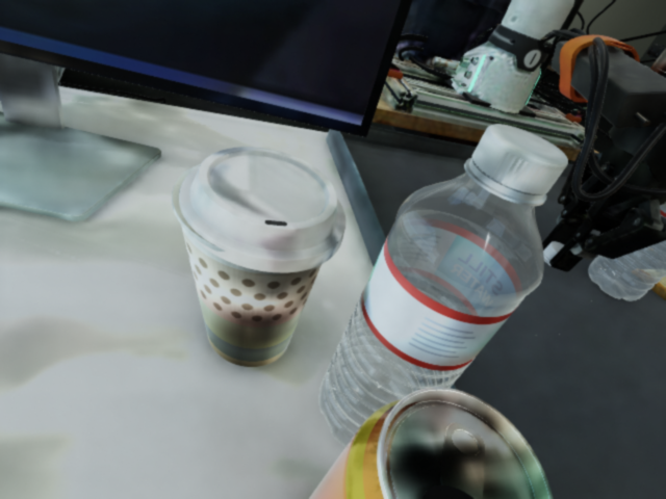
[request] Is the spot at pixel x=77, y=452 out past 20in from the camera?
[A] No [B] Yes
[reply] A
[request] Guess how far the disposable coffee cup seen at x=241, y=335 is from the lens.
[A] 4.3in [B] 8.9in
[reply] B
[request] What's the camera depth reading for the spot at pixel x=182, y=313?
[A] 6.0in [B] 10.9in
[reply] B
